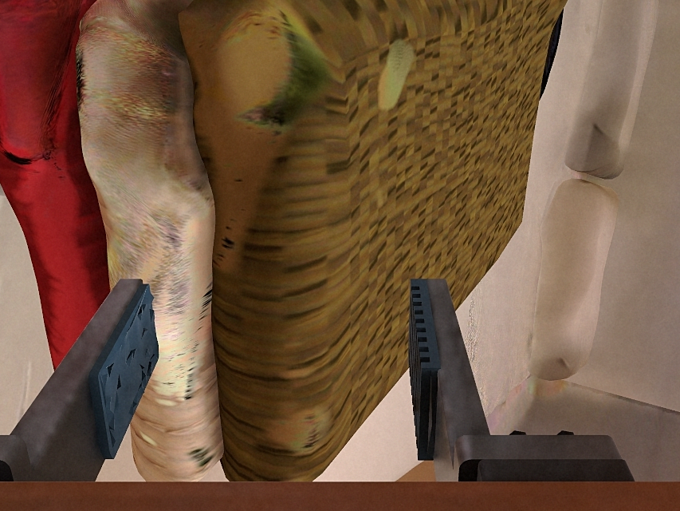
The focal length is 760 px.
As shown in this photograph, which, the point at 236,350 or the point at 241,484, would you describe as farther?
the point at 236,350

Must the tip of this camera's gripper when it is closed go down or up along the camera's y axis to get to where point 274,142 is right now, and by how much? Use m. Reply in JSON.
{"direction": "up", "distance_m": 0.058}

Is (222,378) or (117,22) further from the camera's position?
(222,378)

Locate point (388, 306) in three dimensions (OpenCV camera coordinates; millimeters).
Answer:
(23, 24, 355)

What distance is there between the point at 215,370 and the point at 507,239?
0.265 meters

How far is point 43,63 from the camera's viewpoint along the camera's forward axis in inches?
11.91

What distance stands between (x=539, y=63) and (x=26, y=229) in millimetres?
345

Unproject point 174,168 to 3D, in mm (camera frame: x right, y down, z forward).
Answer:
(-65, -34, 301)

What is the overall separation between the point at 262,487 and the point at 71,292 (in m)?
0.258

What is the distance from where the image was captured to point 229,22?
266mm

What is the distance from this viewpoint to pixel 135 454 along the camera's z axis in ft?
1.206

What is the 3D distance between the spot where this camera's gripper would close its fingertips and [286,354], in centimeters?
11.3

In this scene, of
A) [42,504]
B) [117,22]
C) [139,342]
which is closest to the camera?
[42,504]

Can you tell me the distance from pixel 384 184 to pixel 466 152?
0.104 m

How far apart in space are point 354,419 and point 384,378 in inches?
1.25

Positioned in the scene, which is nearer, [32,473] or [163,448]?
[32,473]

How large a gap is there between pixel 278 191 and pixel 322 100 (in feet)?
0.122

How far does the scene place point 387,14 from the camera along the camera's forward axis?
31.1cm

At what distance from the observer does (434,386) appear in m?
0.154

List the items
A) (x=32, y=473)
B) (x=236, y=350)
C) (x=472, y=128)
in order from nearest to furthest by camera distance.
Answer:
(x=32, y=473) < (x=236, y=350) < (x=472, y=128)

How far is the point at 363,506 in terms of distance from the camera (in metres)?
0.106

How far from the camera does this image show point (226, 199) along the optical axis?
296mm

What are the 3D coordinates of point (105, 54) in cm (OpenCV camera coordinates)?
(-9.1, -7.8, 29.5)

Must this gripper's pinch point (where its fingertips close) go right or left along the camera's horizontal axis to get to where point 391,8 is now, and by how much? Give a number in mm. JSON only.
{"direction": "right", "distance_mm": 36}

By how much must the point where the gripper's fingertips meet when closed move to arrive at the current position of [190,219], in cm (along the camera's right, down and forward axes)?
(-4.4, -3.1, 10.1)

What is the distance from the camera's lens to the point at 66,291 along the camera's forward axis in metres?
0.343

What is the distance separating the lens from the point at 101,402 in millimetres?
158
